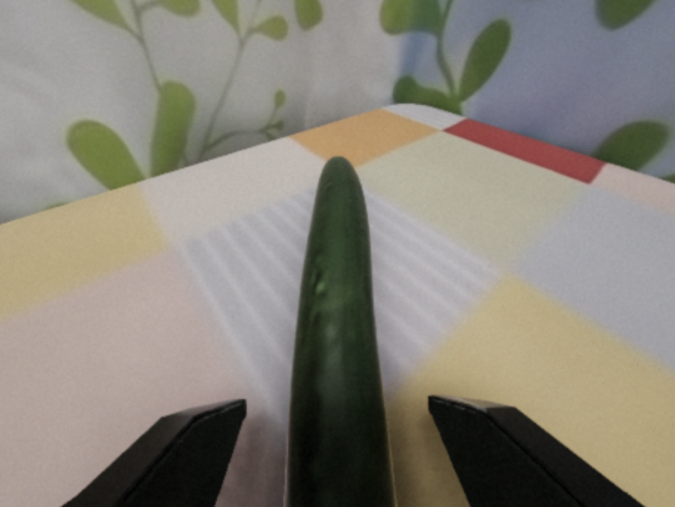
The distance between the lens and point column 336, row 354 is 7.5 centimetres.
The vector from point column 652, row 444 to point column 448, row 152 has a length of 22.5 centimetres.
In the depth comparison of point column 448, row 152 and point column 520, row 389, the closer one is point column 520, row 389.
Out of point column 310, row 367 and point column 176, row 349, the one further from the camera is point column 176, row 349.
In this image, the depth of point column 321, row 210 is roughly 12.6 centimetres.
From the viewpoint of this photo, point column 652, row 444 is 8.7 centimetres away.
